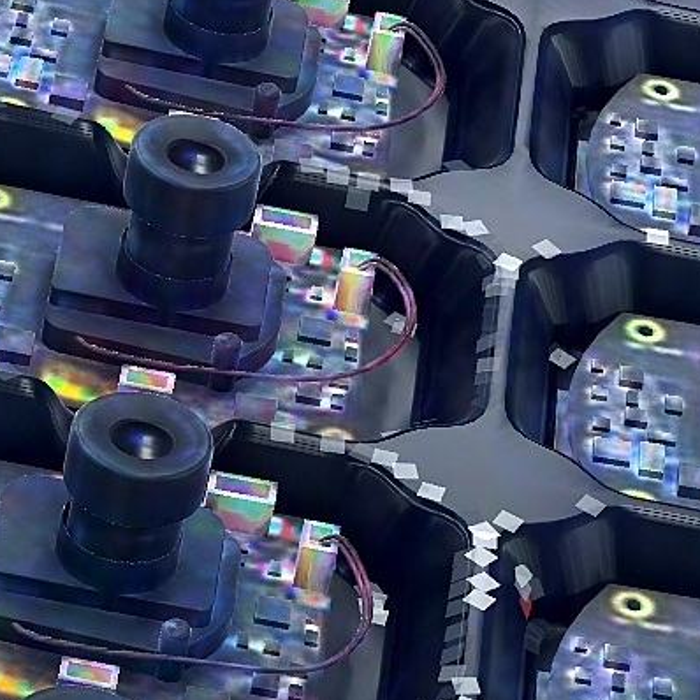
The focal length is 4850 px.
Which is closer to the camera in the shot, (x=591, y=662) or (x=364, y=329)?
(x=591, y=662)

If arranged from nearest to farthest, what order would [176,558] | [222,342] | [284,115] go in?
[176,558] → [222,342] → [284,115]

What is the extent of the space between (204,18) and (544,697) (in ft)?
0.36

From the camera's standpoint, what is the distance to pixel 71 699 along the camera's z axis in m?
0.46

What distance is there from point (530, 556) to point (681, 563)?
0.02m

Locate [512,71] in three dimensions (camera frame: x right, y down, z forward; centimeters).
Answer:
(2.0, -3.4, 59.0)

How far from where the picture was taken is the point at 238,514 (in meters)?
0.52

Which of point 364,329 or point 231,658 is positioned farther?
point 364,329

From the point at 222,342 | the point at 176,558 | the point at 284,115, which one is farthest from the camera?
the point at 284,115

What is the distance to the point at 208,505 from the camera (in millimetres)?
517

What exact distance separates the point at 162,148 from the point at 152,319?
0.065 ft

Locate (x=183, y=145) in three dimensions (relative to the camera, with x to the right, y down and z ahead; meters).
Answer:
(-0.018, -0.023, 0.535)

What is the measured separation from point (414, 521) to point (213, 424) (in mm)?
28

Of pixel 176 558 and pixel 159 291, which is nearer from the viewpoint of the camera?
pixel 176 558

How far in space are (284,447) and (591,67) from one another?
3.91 inches

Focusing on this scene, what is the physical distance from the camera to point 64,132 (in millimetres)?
562

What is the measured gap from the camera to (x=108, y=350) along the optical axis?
0.54m

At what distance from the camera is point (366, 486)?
0.52 metres

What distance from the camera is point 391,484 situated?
520 mm

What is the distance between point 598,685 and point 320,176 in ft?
0.27

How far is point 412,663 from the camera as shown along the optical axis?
50.5 cm

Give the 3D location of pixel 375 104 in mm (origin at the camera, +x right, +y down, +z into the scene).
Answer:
(3, -30, 589)

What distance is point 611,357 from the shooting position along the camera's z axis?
55.7 cm
